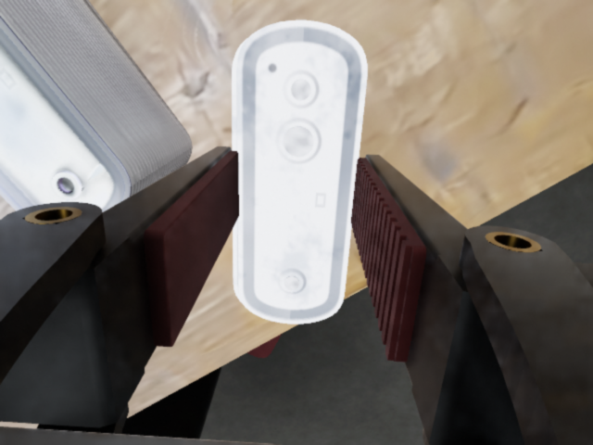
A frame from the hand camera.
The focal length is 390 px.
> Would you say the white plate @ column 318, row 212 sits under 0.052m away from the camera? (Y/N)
N
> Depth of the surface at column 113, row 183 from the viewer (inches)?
4.6
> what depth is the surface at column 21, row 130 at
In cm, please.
11.2
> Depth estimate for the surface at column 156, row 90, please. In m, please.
0.168
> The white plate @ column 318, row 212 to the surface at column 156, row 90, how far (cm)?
9.4
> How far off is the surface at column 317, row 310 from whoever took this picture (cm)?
14.2
